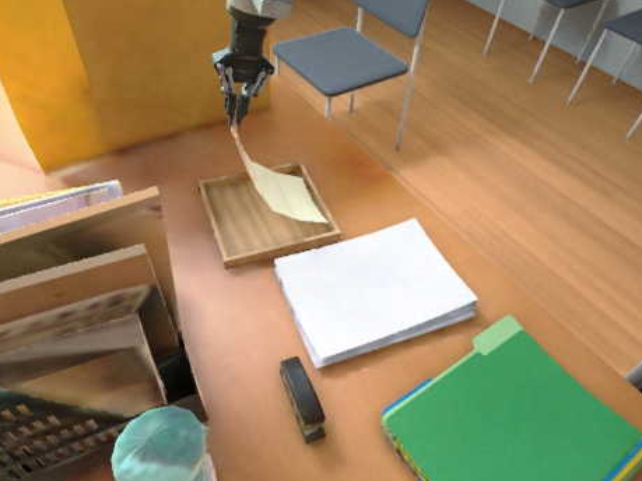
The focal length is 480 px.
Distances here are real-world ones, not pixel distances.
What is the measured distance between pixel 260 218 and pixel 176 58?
1.309 ft

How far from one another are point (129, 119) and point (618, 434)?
1083 mm

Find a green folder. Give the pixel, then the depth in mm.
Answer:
(528, 407), 717 mm

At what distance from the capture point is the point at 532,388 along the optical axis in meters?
0.738

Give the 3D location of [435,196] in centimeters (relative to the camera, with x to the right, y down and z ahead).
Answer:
(52.8, -20.3, 220.7)

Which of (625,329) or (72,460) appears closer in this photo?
(72,460)

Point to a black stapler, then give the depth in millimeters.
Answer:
(312, 407), 667 millimeters

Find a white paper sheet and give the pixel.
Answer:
(329, 304)

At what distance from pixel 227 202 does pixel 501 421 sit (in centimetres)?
64.6

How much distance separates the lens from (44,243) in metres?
0.507

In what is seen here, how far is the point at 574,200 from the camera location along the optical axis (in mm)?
2247

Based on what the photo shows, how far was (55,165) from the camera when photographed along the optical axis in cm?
104.0

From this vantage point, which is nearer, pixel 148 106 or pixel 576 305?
pixel 148 106

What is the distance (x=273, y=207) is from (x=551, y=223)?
168.0cm

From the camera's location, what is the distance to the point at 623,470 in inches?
25.89

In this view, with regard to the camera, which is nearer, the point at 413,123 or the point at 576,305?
the point at 576,305

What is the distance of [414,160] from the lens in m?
2.380

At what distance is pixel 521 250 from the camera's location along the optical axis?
2.009 meters

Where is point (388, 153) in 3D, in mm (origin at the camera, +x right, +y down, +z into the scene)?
(337, -438, 2405)

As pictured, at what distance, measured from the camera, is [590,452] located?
2.198 feet
